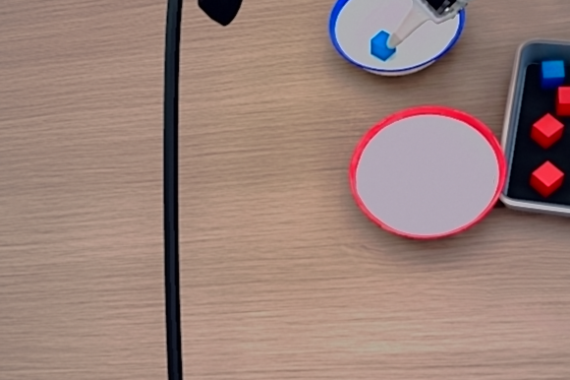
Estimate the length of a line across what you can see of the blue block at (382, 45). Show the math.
True size ≈ 2.7 cm
Edges: (374, 36), (391, 56)
Apparent size = √((391 - 374)² + (56 - 36)²) = 26 px
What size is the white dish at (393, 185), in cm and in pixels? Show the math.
True size ≈ 14.1 cm
Edges: (349, 172), (506, 172)
Apparent size = 506 - 349 = 157 px
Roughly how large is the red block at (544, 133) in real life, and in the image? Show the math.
True size ≈ 2.6 cm
Edges: (537, 142), (556, 119)
Apparent size = √((556 - 537)² + (142 - 119)²) = 30 px
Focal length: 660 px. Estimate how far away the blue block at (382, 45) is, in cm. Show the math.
Depth = focal length × true size / apparent size = 660 × 2.7 / 26 = 68.5 cm
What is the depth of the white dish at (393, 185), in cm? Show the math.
Depth = focal length × true size / apparent size = 660 × 14.1 / 157 = 59.3 cm
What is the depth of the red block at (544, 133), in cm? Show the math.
Depth = focal length × true size / apparent size = 660 × 2.6 / 30 = 57.2 cm
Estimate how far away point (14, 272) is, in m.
0.675
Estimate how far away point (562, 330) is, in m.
0.556
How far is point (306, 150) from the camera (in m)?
0.680
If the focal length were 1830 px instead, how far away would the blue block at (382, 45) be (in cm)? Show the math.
Depth = focal length × true size / apparent size = 1830 × 2.7 / 26 = 190.0 cm
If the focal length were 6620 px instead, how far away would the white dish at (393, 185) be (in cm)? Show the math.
Depth = focal length × true size / apparent size = 6620 × 14.1 / 157 = 594.5 cm
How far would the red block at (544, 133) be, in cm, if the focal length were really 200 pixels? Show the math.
Depth = focal length × true size / apparent size = 200 × 2.6 / 30 = 17.3 cm
